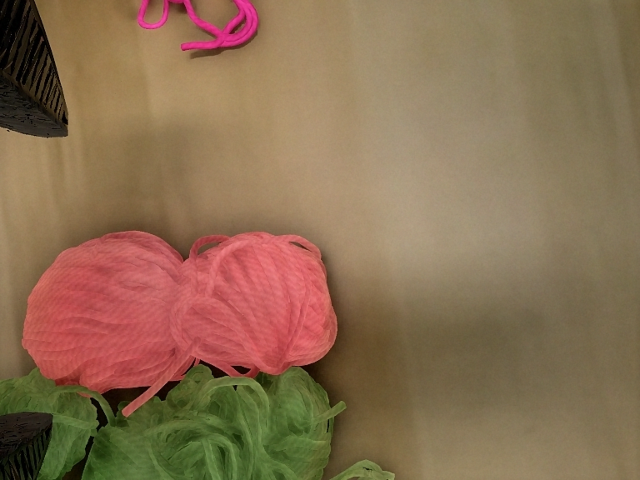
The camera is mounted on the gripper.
fingertip offset to the salmon pink yarn skein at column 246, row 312 (centimetres): 4.5 right, 1.1 down and 3.1 forward
the loose tangled pink yarn at column 237, row 39 offset from gripper (L/R) (centimetres): 3.3 right
the point at column 487, row 22 lateral offset from jaws (centimetres): 12.4 right
